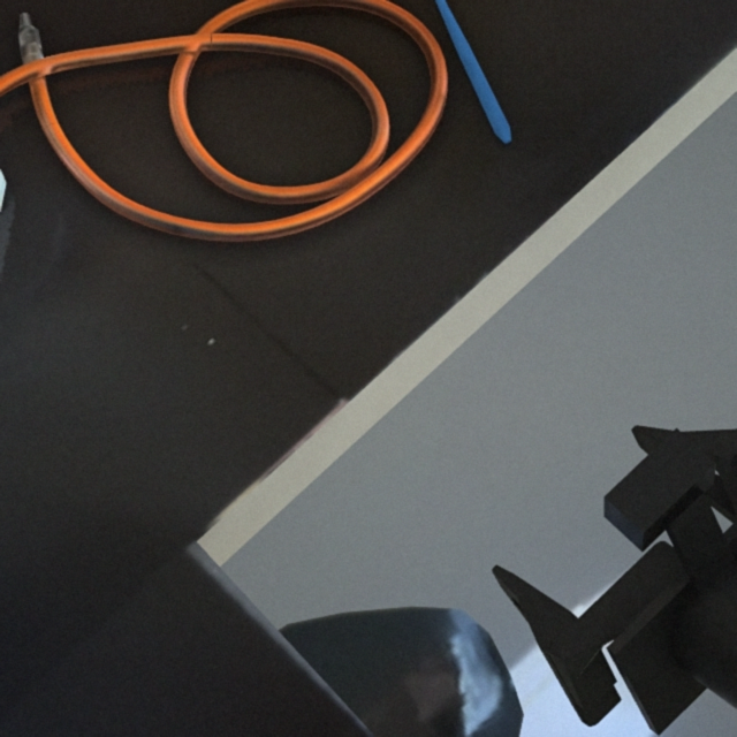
**Distance from camera to the spot at (x=578, y=651): does it exceed 5 feet? (Y/N)**
N

**Distance from the orange cable near (x=350, y=181) to the spot at (x=694, y=541)?**
1.2 feet

**Report the depth value at the orange cable near (x=350, y=181).**
4.5 feet

**Is the spot at (x=302, y=651) further away from the camera than the spot at (x=251, y=9)? (Y/N)**
Y

